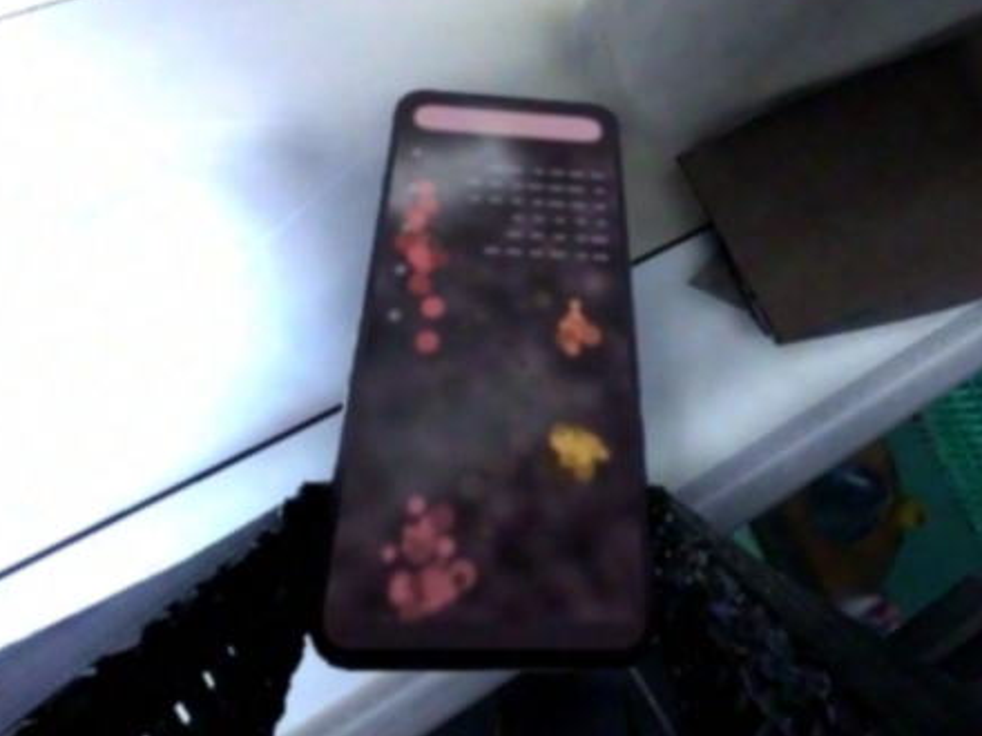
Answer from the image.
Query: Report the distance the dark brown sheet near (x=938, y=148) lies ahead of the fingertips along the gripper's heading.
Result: 4.1 inches.
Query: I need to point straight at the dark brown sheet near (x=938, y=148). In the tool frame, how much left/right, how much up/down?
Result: Right: 6.8 inches; up: 3.2 inches.
